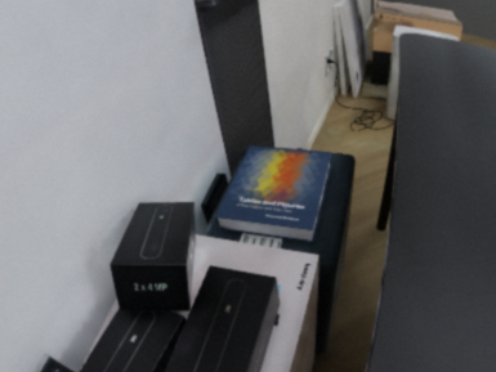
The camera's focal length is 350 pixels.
(1) I'm wondering whether the book seen at (271, 174) is less wide than 300 mm.
Solution: yes
(2) Estimate depth: the book seen at (271, 174). Give it in millimeters.
Solution: 760 mm
